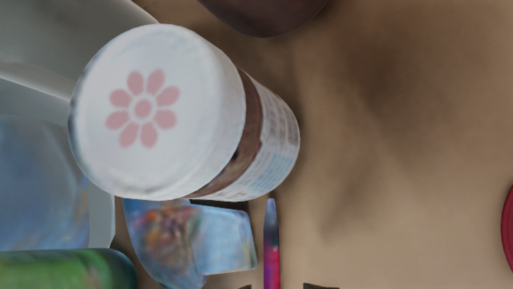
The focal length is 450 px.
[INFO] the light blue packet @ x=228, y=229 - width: 3.9 cm
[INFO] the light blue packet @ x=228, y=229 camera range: 26.9 cm
